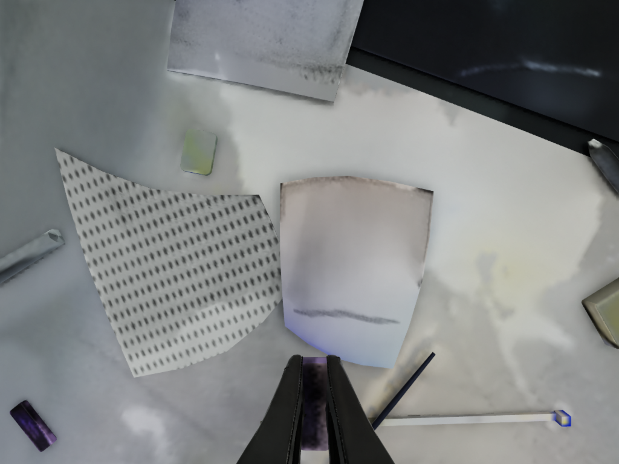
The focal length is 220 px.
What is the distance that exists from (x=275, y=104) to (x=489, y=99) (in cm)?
14.5

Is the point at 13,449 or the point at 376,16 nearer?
the point at 376,16

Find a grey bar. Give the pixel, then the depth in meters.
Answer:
(46, 241), 0.156 meters

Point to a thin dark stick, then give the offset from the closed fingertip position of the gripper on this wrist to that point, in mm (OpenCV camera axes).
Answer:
[385, 411], offset (50, 68, 63)

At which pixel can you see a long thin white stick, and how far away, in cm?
(443, 419), 15.5 cm

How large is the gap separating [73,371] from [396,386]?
9.36 inches

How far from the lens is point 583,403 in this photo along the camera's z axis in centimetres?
15.3

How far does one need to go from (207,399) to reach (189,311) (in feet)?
0.22

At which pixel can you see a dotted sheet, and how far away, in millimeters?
(151,294), 160 millimeters

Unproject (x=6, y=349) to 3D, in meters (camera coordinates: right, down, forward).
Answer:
(-0.228, 0.088, 0.168)

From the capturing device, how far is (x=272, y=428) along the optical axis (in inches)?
2.17

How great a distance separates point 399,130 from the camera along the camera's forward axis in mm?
153

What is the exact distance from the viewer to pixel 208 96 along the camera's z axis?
0.514ft

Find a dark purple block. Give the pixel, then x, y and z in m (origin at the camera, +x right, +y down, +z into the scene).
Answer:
(43, 433), at (-0.197, 0.149, 0.164)

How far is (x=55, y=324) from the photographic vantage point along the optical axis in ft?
0.54

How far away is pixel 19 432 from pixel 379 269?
11.70 inches

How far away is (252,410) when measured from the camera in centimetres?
16.2

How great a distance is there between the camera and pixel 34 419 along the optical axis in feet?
0.54

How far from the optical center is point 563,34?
5.72 inches

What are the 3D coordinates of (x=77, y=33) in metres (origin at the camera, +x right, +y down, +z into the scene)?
(-0.166, -0.142, 0.159)
